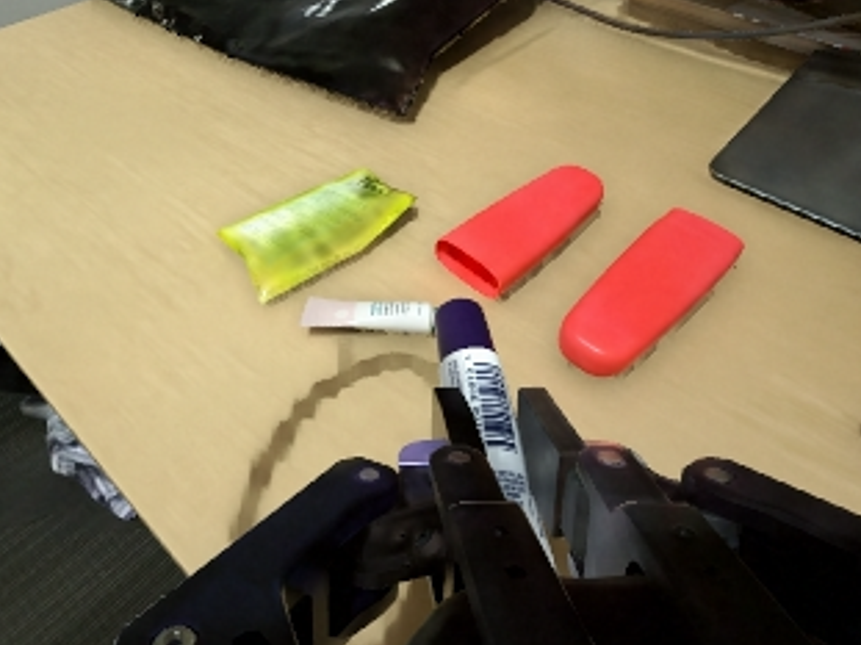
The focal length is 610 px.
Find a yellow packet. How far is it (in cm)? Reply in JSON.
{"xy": [278, 256], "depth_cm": 30.7}
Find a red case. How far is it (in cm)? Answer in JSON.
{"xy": [699, 258], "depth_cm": 29.1}
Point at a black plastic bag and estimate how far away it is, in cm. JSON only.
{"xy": [350, 26], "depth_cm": 44.1}
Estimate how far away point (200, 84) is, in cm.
44.4
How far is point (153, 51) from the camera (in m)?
0.48
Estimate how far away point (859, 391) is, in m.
0.26
